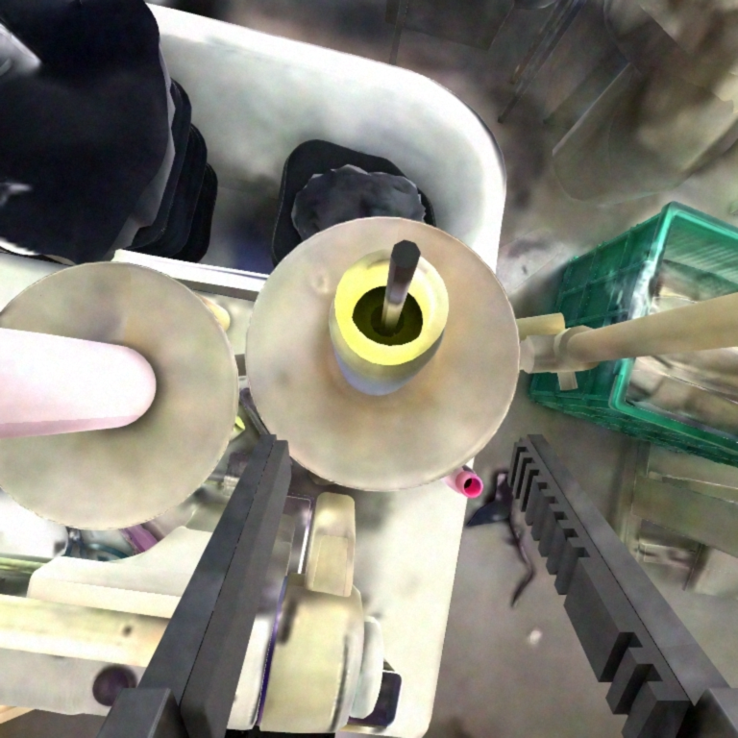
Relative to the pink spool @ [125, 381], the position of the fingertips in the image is lower.
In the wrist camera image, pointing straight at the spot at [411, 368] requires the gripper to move up.
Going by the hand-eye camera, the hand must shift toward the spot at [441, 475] down.
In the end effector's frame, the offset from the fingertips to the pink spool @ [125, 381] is 12 centimetres left, 2 centimetres down and 8 centimetres forward.
